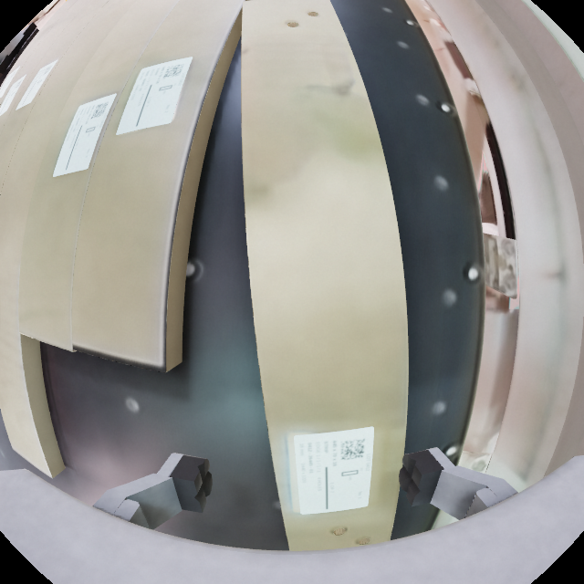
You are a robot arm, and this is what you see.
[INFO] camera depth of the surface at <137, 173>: 4.4 inches
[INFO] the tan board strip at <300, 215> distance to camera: 4.4 inches
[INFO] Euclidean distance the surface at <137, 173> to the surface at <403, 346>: 6.4 inches
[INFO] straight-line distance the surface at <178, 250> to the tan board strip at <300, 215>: 2.5 inches
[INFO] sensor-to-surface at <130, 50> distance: 4.4 inches
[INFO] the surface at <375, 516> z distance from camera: 4.5 inches
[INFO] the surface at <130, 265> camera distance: 4.4 inches
